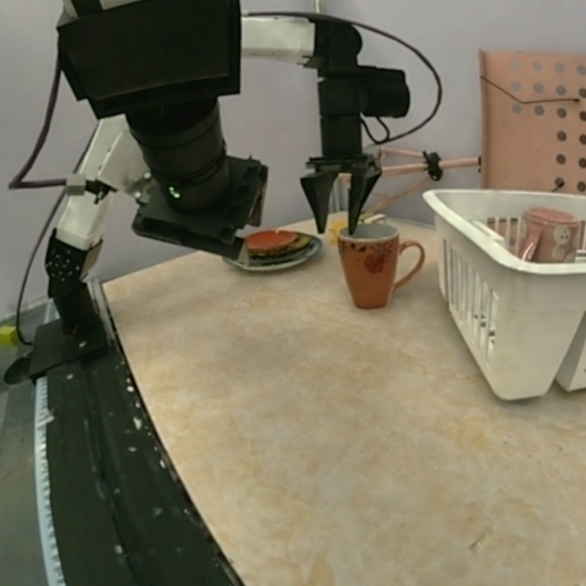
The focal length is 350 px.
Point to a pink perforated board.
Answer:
[528, 139]

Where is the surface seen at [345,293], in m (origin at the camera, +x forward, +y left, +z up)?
(0.528, -0.079, 0.000)

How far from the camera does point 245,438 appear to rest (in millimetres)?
288

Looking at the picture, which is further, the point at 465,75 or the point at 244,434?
the point at 465,75

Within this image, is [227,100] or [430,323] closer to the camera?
[430,323]

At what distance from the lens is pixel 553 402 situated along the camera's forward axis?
26.2cm

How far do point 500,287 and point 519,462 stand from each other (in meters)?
0.142

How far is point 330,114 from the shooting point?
415 millimetres

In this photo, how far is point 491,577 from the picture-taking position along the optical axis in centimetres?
14.1

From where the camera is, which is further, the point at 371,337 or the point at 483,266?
the point at 371,337

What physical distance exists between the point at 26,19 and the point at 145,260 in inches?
27.20

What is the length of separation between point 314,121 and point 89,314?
0.826 meters

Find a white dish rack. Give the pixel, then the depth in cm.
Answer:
(522, 361), 23.9 cm

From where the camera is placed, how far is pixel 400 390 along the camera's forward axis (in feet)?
1.049

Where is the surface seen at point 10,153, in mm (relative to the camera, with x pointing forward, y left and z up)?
(557, 617, 313)

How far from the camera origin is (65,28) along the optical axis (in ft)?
0.285

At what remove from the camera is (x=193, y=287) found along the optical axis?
616 millimetres

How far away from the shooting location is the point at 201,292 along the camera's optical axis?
1.950 ft

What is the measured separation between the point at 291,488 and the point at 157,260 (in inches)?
28.87
